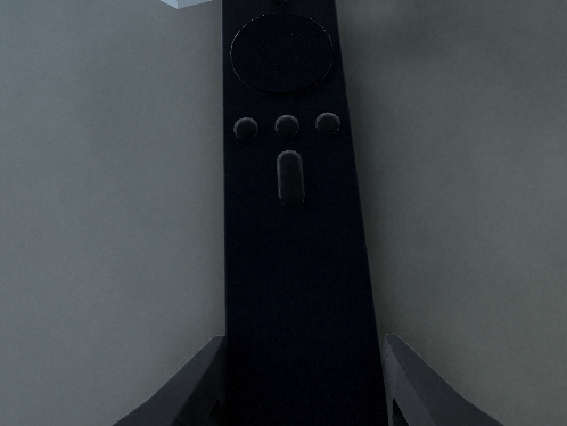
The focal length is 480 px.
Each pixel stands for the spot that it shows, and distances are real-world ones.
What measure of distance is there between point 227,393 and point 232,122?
7.3cm

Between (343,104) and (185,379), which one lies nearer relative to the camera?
(185,379)

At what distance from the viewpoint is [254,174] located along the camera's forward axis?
132 mm

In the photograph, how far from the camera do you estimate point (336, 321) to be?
11.5cm

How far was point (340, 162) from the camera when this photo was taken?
5.20 inches

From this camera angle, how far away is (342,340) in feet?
0.37

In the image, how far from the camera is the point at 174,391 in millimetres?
83

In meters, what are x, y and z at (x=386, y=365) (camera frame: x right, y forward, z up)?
(0.023, 0.108, -0.035)

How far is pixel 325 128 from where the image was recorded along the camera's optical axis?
13.5 centimetres

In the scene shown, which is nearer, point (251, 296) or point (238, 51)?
point (251, 296)

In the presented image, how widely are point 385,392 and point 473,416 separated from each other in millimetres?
40

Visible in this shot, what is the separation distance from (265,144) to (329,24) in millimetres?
47

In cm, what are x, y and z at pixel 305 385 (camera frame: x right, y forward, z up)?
(0.5, 10.9, -4.0)

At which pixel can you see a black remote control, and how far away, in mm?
[284,332], 114 mm

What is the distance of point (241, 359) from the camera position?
4.41 inches

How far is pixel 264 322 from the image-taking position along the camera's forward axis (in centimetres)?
11.5

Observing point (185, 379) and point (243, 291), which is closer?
point (185, 379)
